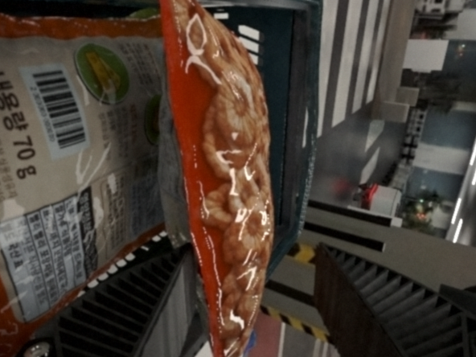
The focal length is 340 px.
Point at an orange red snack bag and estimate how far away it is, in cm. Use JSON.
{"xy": [211, 63], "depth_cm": 10.8}
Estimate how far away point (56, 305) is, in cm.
17.8
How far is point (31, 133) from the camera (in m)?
0.142
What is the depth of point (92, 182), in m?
0.171
